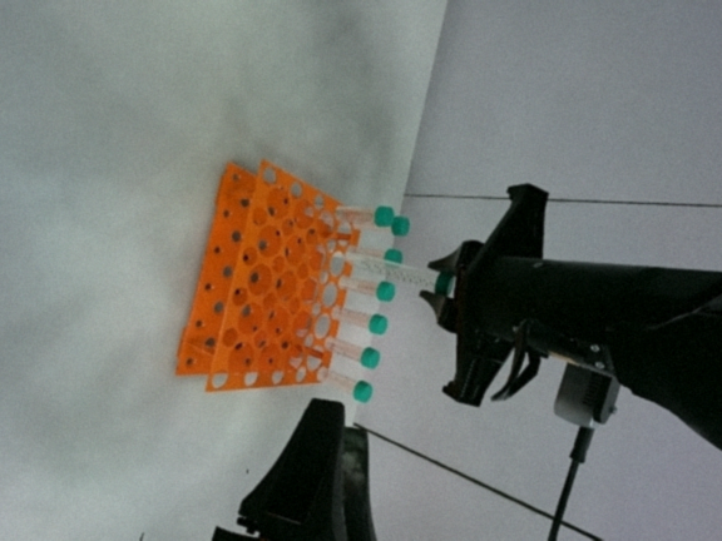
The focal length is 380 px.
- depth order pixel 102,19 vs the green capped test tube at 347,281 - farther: green capped test tube at 347,281
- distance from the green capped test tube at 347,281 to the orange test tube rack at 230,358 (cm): 15.3
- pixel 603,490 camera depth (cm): 47.3
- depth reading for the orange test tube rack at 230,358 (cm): 37.4
